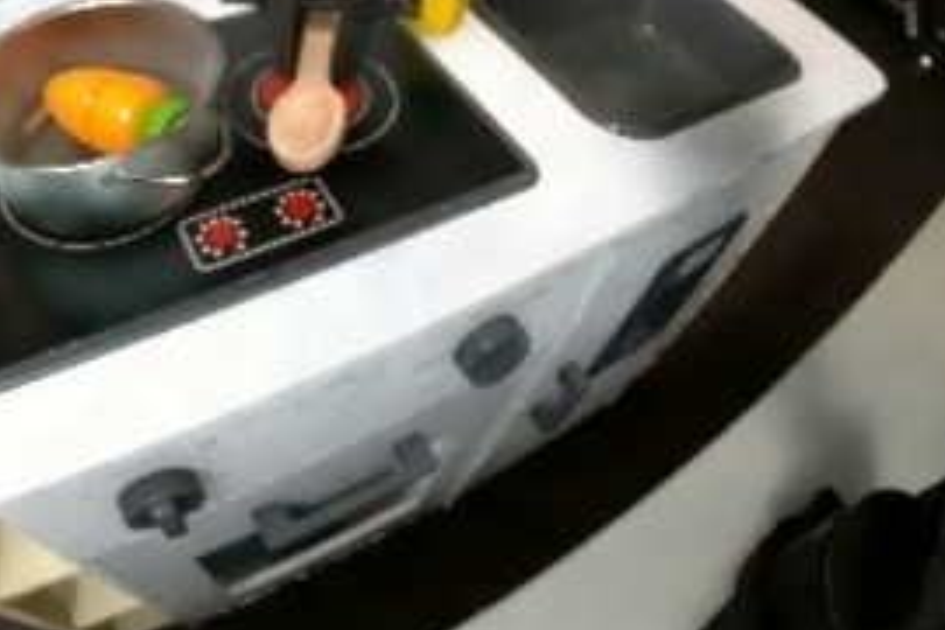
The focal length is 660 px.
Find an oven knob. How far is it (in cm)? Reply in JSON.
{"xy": [502, 355], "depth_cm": 32.1}
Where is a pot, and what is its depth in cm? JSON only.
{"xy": [134, 26], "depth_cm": 30.4}
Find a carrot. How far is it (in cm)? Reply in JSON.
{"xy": [71, 110], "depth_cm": 27.2}
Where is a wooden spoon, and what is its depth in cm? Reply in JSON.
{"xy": [302, 113], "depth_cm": 30.2}
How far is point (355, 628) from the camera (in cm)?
63.7
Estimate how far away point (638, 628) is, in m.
0.284
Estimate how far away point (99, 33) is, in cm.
30.3
